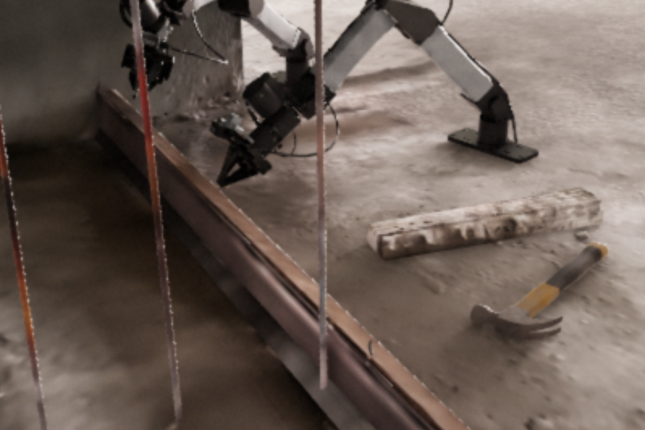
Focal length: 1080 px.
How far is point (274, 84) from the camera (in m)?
2.114
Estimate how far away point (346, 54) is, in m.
2.119
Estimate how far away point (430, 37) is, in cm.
213.9
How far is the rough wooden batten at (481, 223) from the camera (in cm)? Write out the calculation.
True size ≈ 44.4 cm
Endpoints: (368, 243), (601, 203)
Size in pixels = √((601 − 368)² + (243 − 203)²) = 236 px
Distance = focal length × true size ÷ size in pixels = 1080 × 44.4 ÷ 236 = 203.2 cm
